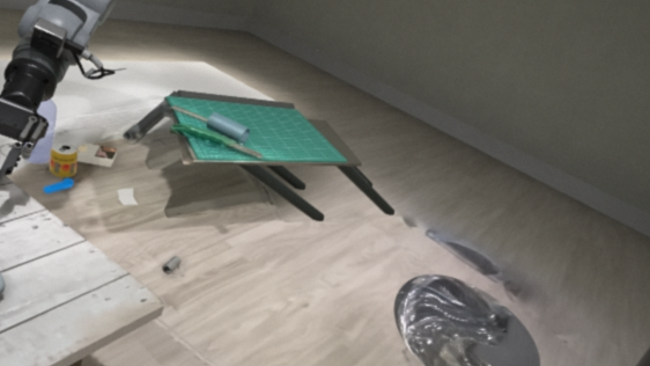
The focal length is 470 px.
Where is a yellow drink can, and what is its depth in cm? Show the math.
Location: (60, 156)
Endpoints: (63, 142), (63, 176)
Size in pixels = 176 - 142 = 34 px
Physical size ≈ 8.2 cm
Depth = focal length · physical size / size in pixels = 470 · 8.2 / 34 = 113.4 cm
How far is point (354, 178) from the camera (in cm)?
134.0
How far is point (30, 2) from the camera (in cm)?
216.3
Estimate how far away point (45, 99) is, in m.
0.703
